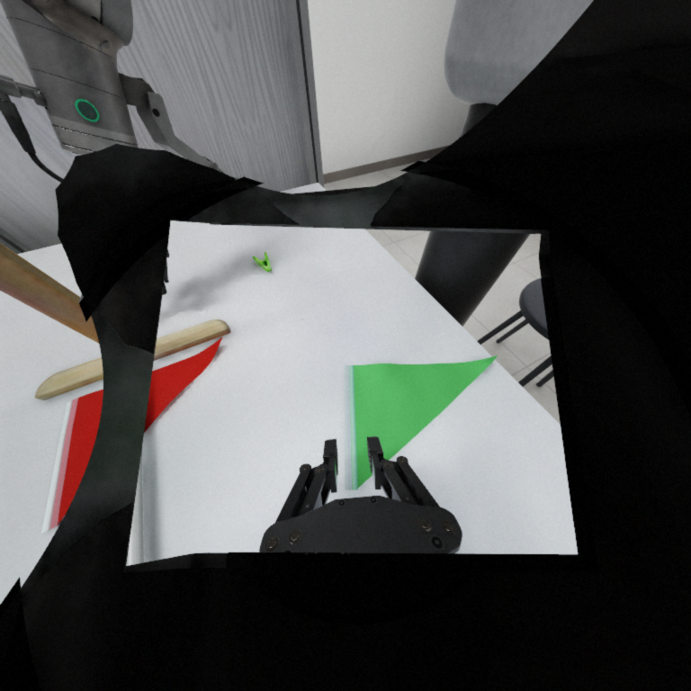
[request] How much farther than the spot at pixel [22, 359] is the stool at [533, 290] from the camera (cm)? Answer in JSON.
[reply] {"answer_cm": 44}
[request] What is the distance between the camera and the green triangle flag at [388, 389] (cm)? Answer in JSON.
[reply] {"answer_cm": 26}
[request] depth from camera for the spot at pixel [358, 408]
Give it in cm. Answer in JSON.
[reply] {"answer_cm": 25}
